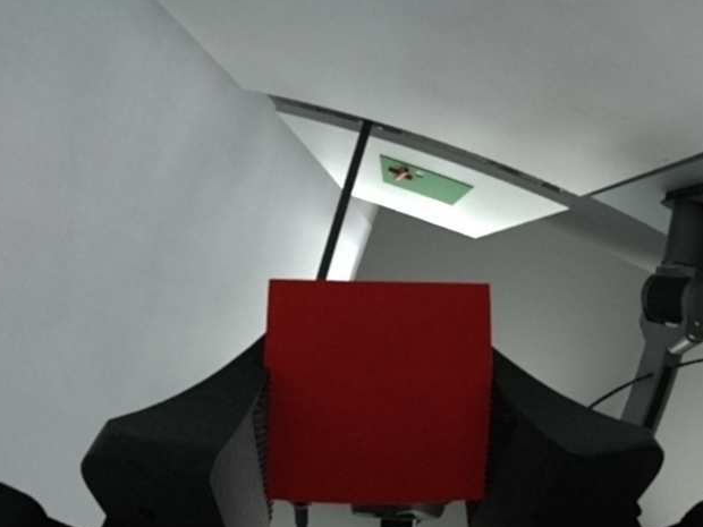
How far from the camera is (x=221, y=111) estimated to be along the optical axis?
60.1 cm

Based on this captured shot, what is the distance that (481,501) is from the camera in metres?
0.07

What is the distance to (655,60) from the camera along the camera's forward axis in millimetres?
195

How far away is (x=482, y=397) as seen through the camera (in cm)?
7.8

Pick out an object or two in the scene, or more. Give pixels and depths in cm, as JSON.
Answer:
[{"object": "board", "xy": [449, 194], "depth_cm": 94.7}, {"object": "red cube", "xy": [341, 404], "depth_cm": 7.8}]

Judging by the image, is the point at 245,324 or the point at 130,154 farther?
the point at 245,324

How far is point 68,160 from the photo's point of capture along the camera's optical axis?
1.080 feet

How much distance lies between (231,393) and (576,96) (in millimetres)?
374

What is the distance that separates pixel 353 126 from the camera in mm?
706

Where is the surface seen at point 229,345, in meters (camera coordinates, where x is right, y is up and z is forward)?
(-0.338, -0.226, 1.039)

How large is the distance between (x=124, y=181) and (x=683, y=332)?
69.0cm

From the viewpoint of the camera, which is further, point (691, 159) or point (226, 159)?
point (226, 159)

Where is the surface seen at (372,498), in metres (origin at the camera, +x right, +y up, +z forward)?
(0.005, -0.050, 0.073)

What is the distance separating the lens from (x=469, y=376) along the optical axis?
7.9cm

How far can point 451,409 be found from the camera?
7.7 cm

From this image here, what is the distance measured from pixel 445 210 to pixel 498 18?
1011 mm

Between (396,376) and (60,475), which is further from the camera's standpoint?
(60,475)

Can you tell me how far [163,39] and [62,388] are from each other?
1.541 feet
